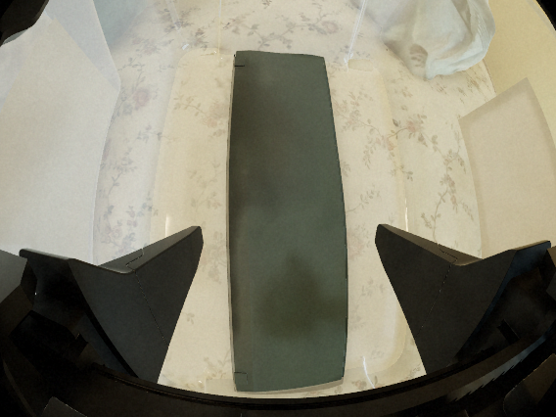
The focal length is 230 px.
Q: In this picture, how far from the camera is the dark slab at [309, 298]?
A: Approx. 0.230 m
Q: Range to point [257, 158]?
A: Approx. 0.243 m
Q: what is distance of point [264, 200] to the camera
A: Approx. 0.237 m
